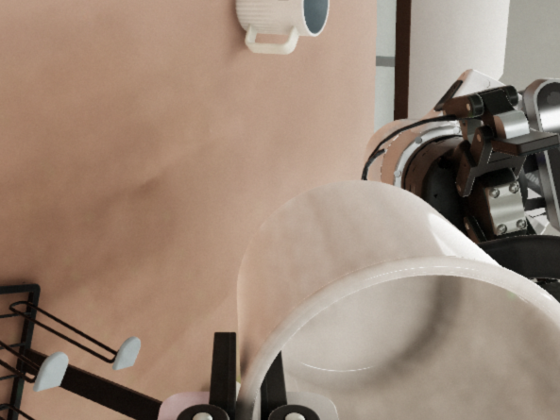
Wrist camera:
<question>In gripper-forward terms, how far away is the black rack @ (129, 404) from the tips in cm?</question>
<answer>24.9 centimeters from the fingertips.</answer>
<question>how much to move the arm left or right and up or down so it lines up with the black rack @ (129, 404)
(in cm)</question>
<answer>8.7 centimeters to the left and 19.3 centimeters down.</answer>
